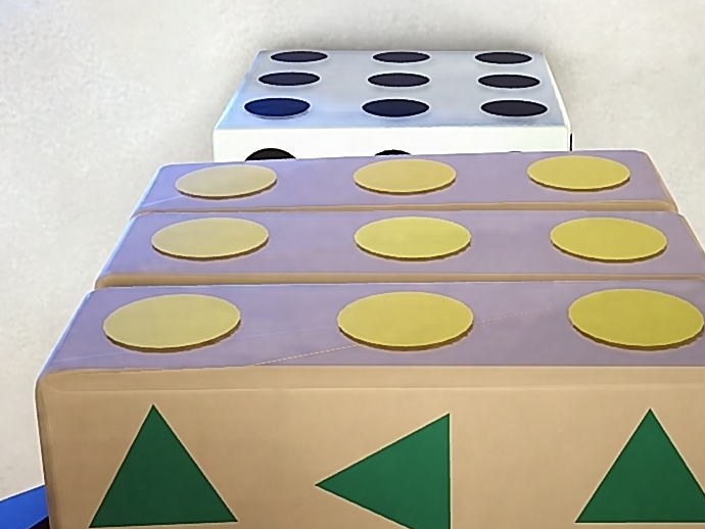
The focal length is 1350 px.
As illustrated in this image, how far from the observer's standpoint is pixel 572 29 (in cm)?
26.3

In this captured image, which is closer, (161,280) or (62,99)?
(161,280)

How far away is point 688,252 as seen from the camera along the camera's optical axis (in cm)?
12.5

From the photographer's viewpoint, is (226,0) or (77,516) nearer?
(77,516)

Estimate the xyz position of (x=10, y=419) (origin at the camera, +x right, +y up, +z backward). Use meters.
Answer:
(-0.075, -0.034, -0.302)

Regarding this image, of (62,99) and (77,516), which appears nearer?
(77,516)

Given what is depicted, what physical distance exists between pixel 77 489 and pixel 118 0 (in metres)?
0.175

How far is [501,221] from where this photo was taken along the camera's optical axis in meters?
0.134

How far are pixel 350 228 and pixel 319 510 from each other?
0.034 metres

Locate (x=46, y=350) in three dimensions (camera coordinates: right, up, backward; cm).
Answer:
(-6.6, -1.8, -29.5)

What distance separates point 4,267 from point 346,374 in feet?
0.653

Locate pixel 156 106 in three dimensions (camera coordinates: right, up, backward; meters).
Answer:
(-0.039, 0.032, -0.274)

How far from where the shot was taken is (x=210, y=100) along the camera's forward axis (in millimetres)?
272

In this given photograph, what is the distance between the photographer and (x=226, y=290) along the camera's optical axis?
0.119 metres

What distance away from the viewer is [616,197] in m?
0.138

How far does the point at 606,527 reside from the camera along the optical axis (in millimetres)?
107

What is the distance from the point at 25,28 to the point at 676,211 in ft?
0.556

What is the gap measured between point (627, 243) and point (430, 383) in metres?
0.033

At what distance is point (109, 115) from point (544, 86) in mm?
92

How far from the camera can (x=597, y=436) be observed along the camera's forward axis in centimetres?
10.4

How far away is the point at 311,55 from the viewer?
0.850ft
